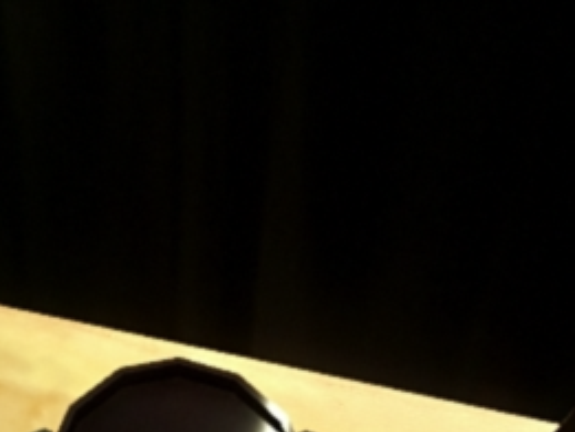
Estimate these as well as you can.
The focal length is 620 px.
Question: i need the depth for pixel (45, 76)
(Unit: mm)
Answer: ~636 millimeters

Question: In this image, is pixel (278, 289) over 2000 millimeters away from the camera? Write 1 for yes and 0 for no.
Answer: 0

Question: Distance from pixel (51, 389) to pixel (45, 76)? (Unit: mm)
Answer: ~382 millimeters

